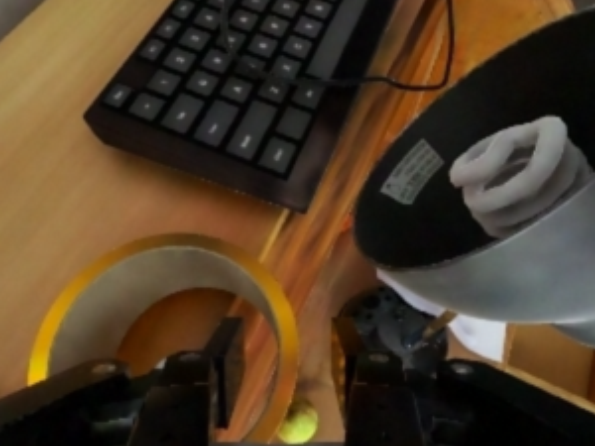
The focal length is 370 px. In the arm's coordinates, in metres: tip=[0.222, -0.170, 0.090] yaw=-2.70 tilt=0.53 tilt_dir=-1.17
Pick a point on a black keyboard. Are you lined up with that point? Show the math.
Black keyboard: pixel (169, 88)
Spot straight below the gripper: (287, 355)
Offset right in the image ~ -0.066 m
Offset up in the image ~ 0.141 m
Image right, in the arm's axes = (cos(yaw), sin(yaw)) = (cos(-2.70), sin(-2.70)) = (-0.904, -0.427)
Image up, in the arm's axes = (-sin(yaw), cos(yaw)) = (0.427, -0.904)
Move = offset right * image right + offset up * image up = -0.066 * (-0.904, -0.427) + 0.141 * (0.427, -0.904) = (0.120, -0.099) m
New position = tip + move = (0.222, -0.170) + (0.120, -0.099) = (0.342, -0.269) m
Distance to move = sqrt(0.120**2 + (-0.099)**2) = 0.156 m
Lined up (within 0.02 m)? 0.156 >= 0.02, so no
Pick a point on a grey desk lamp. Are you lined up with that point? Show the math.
Grey desk lamp: pixel (484, 215)
Spot straight below the gripper: (287, 355)
Offset right in the image ~ 0.080 m
Offset up in the image ~ 0.051 m
Image right, in the arm's axes = (cos(yaw), sin(yaw)) = (cos(-2.70), sin(-2.70)) = (-0.904, -0.427)
Image up, in the arm's axes = (-sin(yaw), cos(yaw)) = (0.427, -0.904)
Move = offset right * image right + offset up * image up = 0.080 * (-0.904, -0.427) + 0.051 * (0.427, -0.904) = (-0.051, -0.080) m
New position = tip + move = (0.222, -0.170) + (-0.051, -0.080) = (0.171, -0.250) m
Distance to move = sqrt((-0.051)**2 + (-0.080)**2) = 0.095 m
Lined up (within 0.02 m)? 0.095 >= 0.02, so no
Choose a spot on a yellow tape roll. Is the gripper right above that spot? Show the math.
Yellow tape roll: pixel (112, 296)
Spot straight below the gripper: (287, 355)
Offset right in the image ~ -0.072 m
Offset up in the image ~ 0.019 m
Image right, in the arm's axes = (cos(yaw), sin(yaw)) = (cos(-2.70), sin(-2.70)) = (-0.904, -0.427)
Image up, in the arm's axes = (-sin(yaw), cos(yaw)) = (0.427, -0.904)
Move = offset right * image right + offset up * image up = -0.072 * (-0.904, -0.427) + 0.019 * (0.427, -0.904) = (0.073, 0.014) m
New position = tip + move = (0.222, -0.170) + (0.073, 0.014) = (0.295, -0.156) m
Distance to move = sqrt(0.073**2 + 0.014**2) = 0.074 m
Lined up (within 0.02 m)? 0.074 >= 0.02, so no
